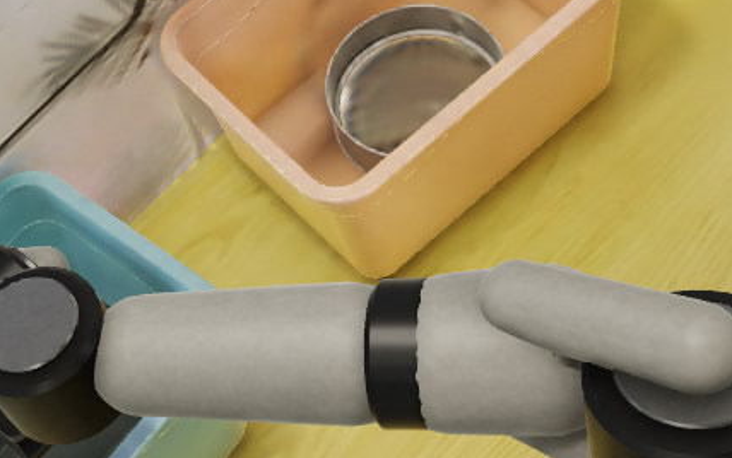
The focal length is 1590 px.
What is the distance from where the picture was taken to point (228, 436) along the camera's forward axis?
1151 mm

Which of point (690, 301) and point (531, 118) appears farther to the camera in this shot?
point (531, 118)

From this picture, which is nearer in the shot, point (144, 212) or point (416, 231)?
point (416, 231)

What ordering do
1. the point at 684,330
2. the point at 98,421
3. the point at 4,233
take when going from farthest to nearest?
the point at 4,233, the point at 98,421, the point at 684,330

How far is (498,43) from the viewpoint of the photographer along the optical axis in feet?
4.115

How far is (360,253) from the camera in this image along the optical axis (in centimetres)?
118.1

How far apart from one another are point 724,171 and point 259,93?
1.221 feet

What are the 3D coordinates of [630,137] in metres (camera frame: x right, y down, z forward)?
(0.209, -0.073, 1.259)

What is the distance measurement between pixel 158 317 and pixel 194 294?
2.0cm

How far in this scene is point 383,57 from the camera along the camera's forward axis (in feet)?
4.284

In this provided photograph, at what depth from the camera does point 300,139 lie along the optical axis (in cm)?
129.2

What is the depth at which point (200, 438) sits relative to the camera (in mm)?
1111

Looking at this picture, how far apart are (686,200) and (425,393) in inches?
24.74

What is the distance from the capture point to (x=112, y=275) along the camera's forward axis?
114.8 cm

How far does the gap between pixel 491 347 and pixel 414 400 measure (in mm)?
40

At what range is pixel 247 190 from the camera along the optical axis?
1.280 meters

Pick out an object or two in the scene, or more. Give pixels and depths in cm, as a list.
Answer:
- peach storage bin (554,9): 129.3 cm

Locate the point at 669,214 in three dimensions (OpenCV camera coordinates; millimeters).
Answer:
(232, -11, 1223)
